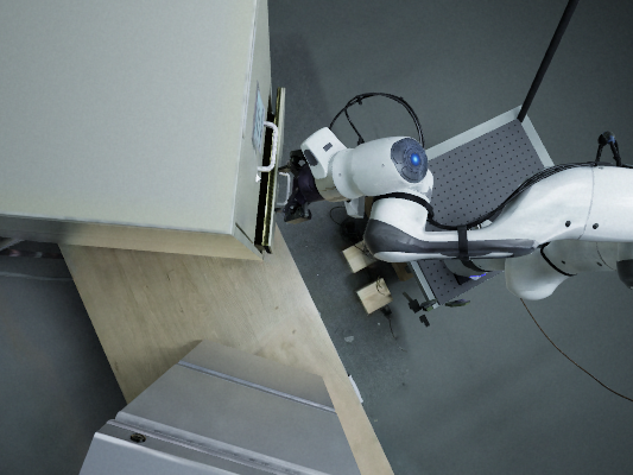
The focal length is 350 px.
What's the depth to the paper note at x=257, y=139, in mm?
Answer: 545 mm
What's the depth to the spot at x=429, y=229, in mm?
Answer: 1206 mm
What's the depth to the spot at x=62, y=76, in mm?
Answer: 390 mm
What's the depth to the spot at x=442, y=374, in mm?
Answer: 2071 mm
